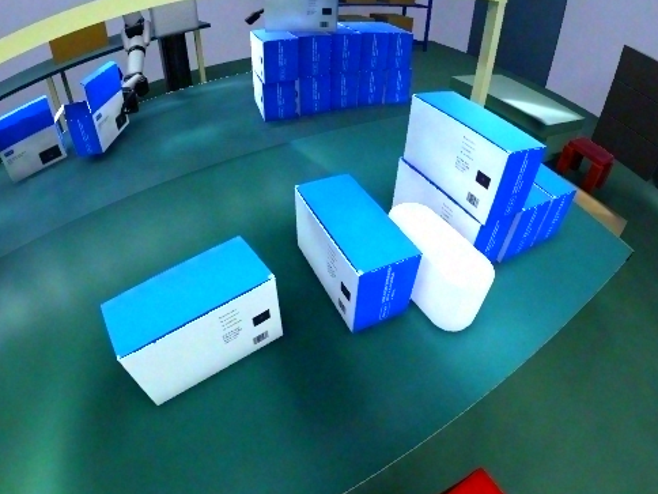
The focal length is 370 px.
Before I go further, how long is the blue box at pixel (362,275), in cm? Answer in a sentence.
I'd guess 20.9 centimeters.
